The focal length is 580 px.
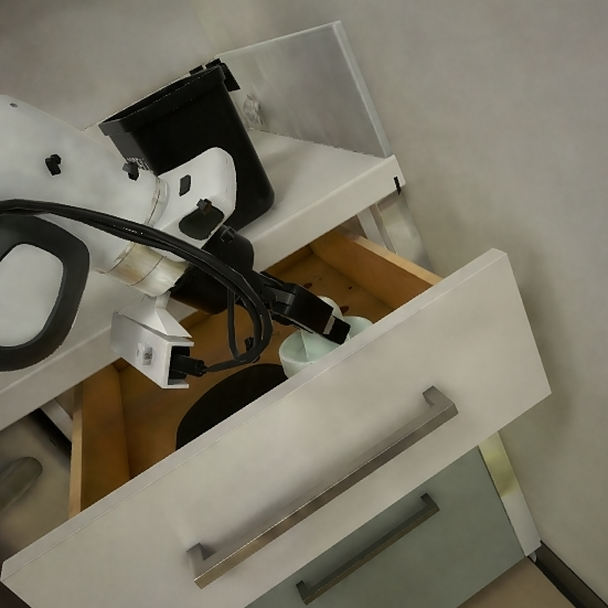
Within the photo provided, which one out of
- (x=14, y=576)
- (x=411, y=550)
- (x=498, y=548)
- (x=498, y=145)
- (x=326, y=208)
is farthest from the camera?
(x=498, y=548)

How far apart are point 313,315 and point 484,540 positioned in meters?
0.67

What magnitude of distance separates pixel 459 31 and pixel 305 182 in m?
0.32

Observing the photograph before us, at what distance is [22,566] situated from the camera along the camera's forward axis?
0.41 m

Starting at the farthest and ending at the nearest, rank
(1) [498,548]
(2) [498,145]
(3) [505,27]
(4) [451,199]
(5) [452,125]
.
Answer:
(1) [498,548] > (4) [451,199] > (5) [452,125] > (2) [498,145] > (3) [505,27]

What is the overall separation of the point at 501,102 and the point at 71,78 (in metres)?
0.92

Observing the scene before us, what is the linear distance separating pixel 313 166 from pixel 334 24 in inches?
7.92

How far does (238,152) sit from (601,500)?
0.58 metres

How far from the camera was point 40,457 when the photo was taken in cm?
64.7

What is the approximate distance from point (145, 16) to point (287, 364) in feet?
2.79

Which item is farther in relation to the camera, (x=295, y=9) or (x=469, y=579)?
(x=469, y=579)

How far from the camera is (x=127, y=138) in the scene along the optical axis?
640 millimetres

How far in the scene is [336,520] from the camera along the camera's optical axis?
49.4cm

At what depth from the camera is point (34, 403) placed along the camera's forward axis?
615 mm

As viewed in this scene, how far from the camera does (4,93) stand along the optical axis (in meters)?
1.06

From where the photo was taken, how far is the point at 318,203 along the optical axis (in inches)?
25.51

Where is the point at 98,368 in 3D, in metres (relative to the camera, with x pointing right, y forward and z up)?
(-0.220, 0.625, -0.069)

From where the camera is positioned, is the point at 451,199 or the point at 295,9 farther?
the point at 295,9

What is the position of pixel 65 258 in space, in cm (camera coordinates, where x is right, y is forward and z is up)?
(-15.8, 38.9, 3.0)

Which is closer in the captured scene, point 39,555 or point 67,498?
point 39,555

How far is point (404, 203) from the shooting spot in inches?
27.77

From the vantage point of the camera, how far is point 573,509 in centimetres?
77.8

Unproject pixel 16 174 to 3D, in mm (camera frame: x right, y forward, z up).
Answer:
(-183, 373, 82)
